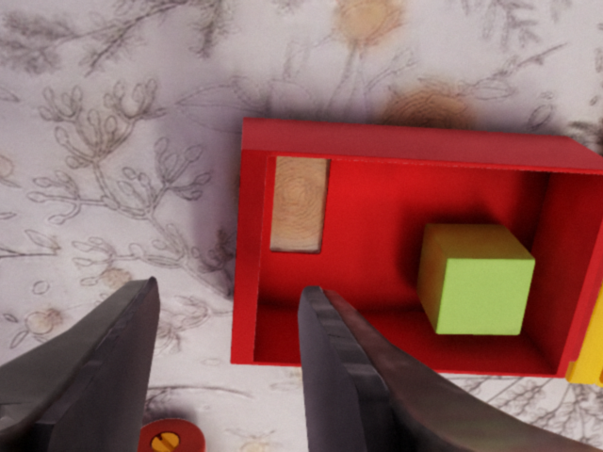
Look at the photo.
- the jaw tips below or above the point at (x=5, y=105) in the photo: below
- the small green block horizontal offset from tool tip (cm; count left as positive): -6
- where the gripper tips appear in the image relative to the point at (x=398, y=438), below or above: above
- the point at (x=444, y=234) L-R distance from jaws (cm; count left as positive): -6
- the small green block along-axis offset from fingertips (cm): 2
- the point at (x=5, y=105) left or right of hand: left
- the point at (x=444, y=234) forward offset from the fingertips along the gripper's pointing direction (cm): 4
